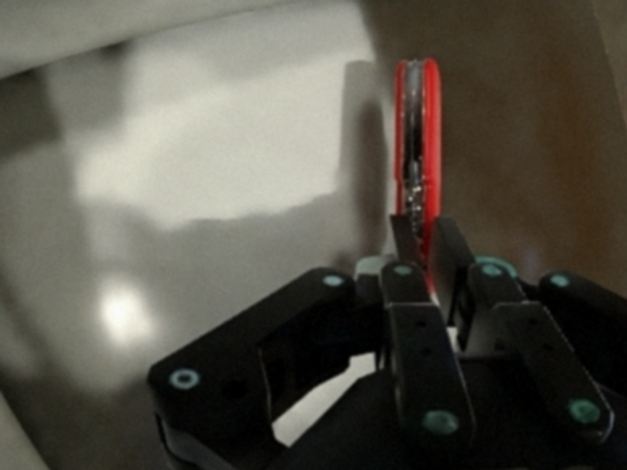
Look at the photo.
What's the distance from my viewpoint to the spot at pixel x=287, y=46? [centimeters]
About 18.3 cm from the camera.
Give me the direct distance from the spot at pixel x=49, y=141 to the spot at pixel x=272, y=311. [centimeters]
approx 9.1 cm
Please compare the spot at pixel x=483, y=242 and the spot at pixel x=272, y=311 and say which is nearer to the camera.
The spot at pixel x=272, y=311 is closer.
What's farther from the viewpoint: the spot at pixel x=516, y=111 or the spot at pixel x=49, y=141?
The spot at pixel x=516, y=111, it's more distant.
The spot at pixel x=490, y=138 — depth? [centimeters]
Its depth is about 25.0 cm.
How far does the spot at pixel x=558, y=394 lie from the point of view of this shot? [centimeters]
I'd estimate 7.7 cm.
